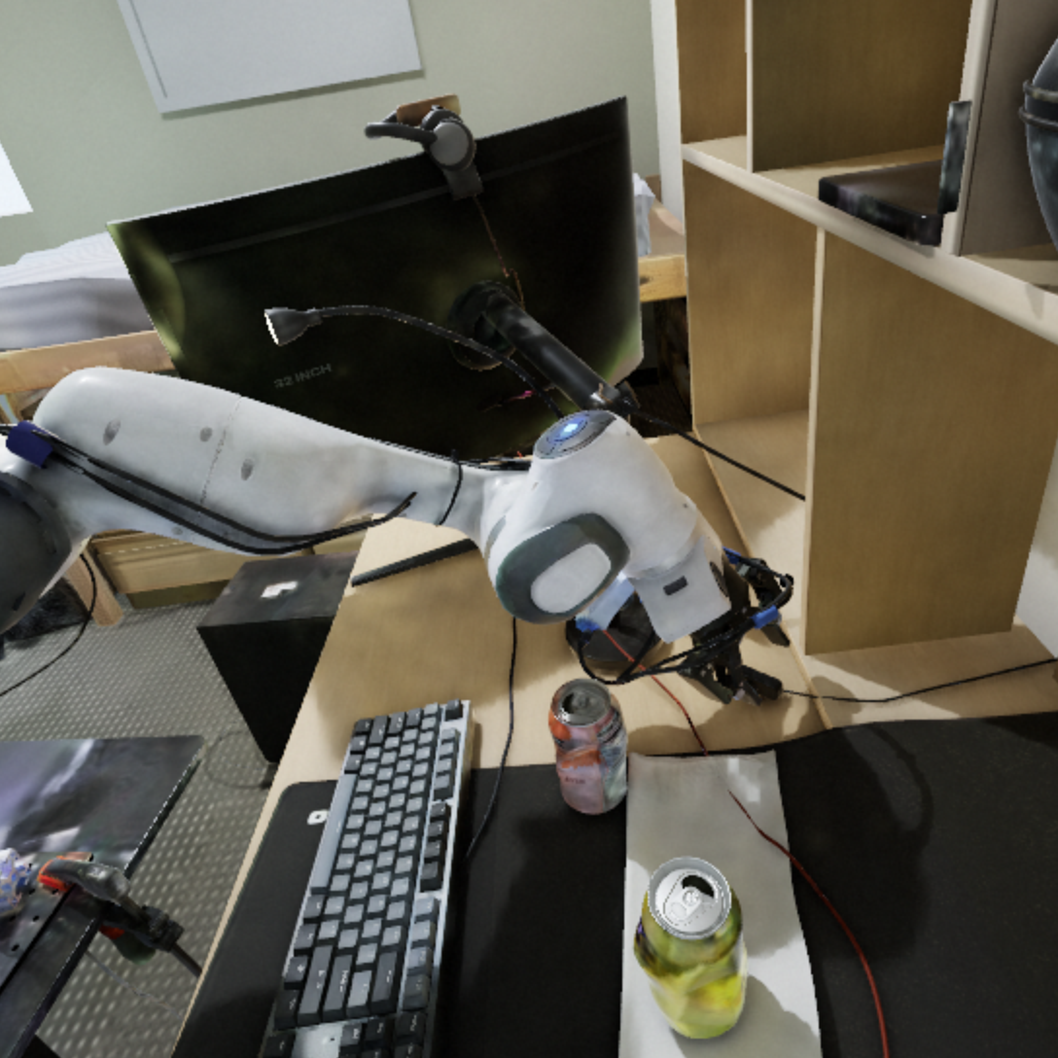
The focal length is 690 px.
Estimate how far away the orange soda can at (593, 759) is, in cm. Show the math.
Real size ≈ 12.4 cm
Edges: (578, 678), (603, 812)
Size in pixels = sqrt((603 - 578)^2 + (812 - 678)^2) = 136 px
Depth = focal length * real size / size in pixels = 690 * 12.4 / 136 = 62.9 cm
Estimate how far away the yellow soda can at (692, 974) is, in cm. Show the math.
Real size ≈ 12.5 cm
Edges: (678, 857), (700, 1038)
Size in pixels = sqrt((700 - 678)^2 + (1038 - 857)^2) = 182 px
Depth = focal length * real size / size in pixels = 690 * 12.5 / 182 = 47.4 cm
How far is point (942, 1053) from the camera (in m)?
0.45
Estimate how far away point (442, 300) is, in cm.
87.1
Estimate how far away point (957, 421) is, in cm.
61.9
